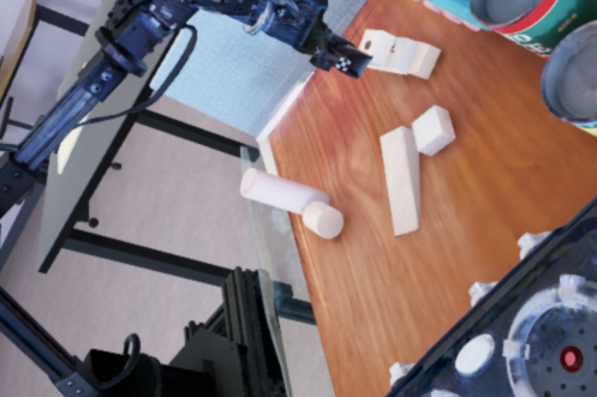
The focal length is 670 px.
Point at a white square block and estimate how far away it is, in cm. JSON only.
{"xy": [430, 139], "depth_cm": 55.9}
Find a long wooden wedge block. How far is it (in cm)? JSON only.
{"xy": [404, 181], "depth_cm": 58.0}
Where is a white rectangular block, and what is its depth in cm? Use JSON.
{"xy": [398, 62], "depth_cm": 61.0}
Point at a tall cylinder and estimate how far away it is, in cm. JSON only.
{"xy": [292, 197], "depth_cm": 66.7}
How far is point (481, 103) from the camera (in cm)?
54.4
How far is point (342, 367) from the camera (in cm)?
58.8
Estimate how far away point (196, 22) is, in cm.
93.7
